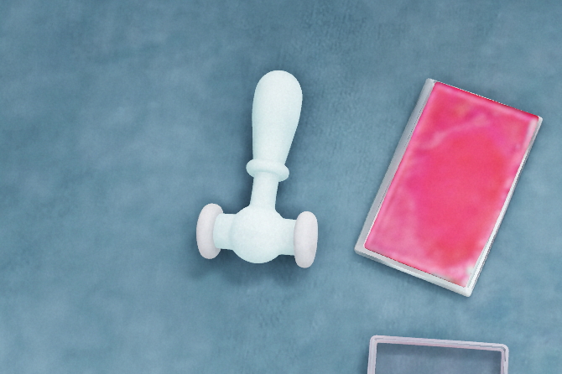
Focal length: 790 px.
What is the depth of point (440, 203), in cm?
49.0
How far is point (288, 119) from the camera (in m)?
0.496
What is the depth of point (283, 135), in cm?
49.5
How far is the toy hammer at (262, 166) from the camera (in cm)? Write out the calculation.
Actual size ~ 12.2 cm
Edges: (254, 263), (271, 71)
Size in pixels = sqrt((271 - 254)**2 + (263 - 71)**2) = 193 px
Distance from the camera = focal length * actual size / size in pixels = 790 * 12.2 / 193 = 49.9 cm
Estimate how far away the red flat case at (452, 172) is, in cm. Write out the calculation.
Actual size ~ 12.2 cm
Edges: (411, 274), (484, 97)
Size in pixels = sqrt((484 - 411)**2 + (274 - 97)**2) = 191 px
Distance from the camera = focal length * actual size / size in pixels = 790 * 12.2 / 191 = 50.5 cm
